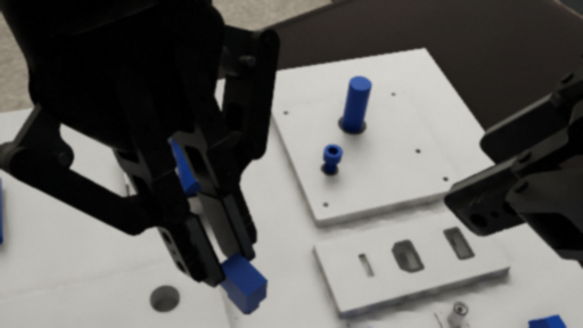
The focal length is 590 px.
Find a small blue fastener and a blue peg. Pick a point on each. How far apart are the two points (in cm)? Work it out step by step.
Small blue fastener: at (334, 158), depth: about 39.6 cm
Blue peg: at (358, 98), depth: about 41.4 cm
Gap in the image plane: about 4.6 cm
Depth gap = 41.4 - 39.6 = 1.8 cm
Total distance = sqrt(gap in the image plane^2 + depth gap^2) = sqrt(4.6^2 + 1.8^2) = 4.9 cm
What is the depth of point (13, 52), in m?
1.654
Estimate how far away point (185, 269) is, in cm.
26.4
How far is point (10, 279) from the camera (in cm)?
35.1
